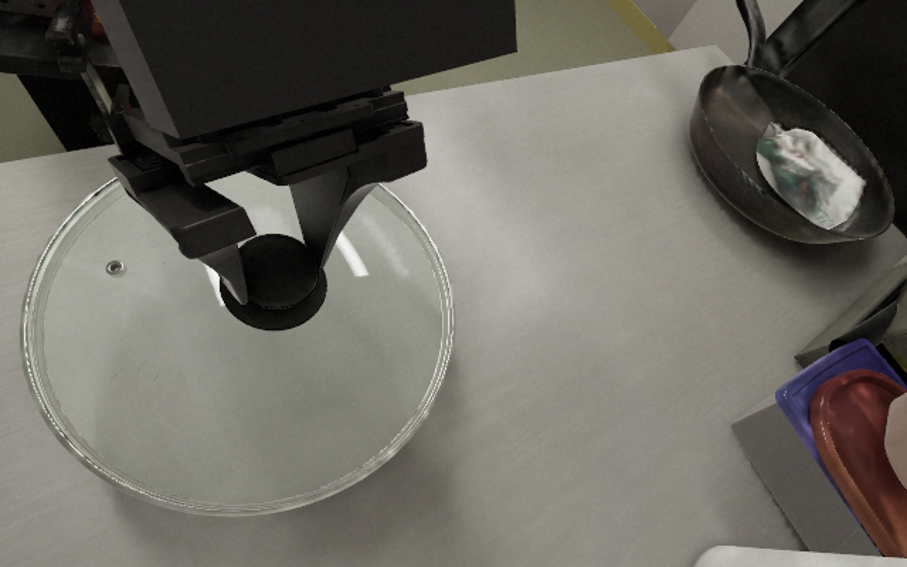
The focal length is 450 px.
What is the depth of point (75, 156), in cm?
37.2
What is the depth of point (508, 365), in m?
0.397
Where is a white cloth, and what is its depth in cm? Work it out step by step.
Pixel: (782, 156)
Edges: (762, 132), (850, 214)
Span in the image = sqrt((850 - 762)^2 + (214 - 132)^2) = 120 px
Physical span ≈ 17.4 cm
Depth = focal length * physical span / span in the image = 450 * 17.4 / 120 = 65.2 cm
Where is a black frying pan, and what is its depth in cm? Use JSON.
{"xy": [740, 122], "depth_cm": 70.8}
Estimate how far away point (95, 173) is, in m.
0.370
